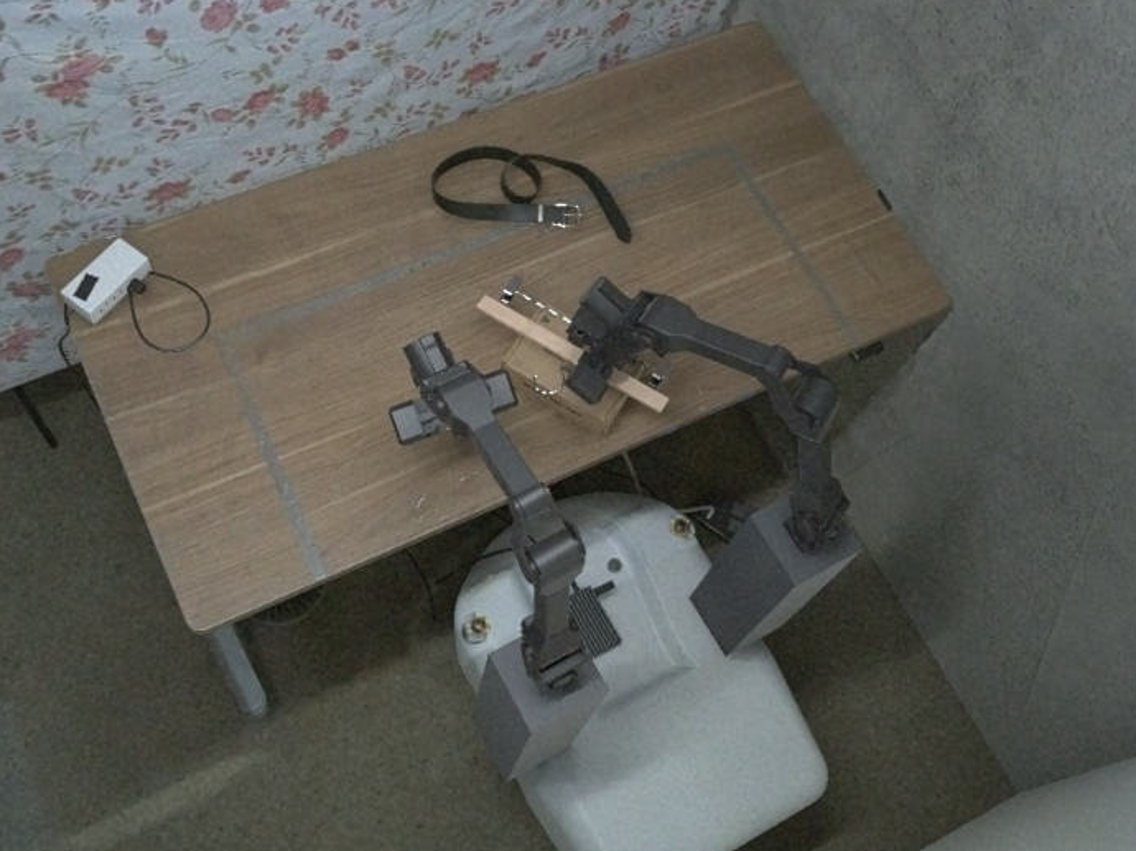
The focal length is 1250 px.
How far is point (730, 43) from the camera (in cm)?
252.4
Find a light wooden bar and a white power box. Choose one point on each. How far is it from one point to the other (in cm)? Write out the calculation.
Light wooden bar: pixel (502, 313), depth ≈ 208.8 cm
White power box: pixel (117, 260), depth ≈ 212.1 cm
Difference in the image plane ≈ 66.0 cm
Depth difference = 212.1 − 208.8 = 3.3 cm
Total distance = √(difference in the image plane² + depth difference²) = √(66.0² + 3.3²) = 66.1 cm
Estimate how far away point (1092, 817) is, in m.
1.948
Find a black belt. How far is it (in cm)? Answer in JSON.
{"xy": [618, 223], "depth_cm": 229.9}
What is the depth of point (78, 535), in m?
2.828
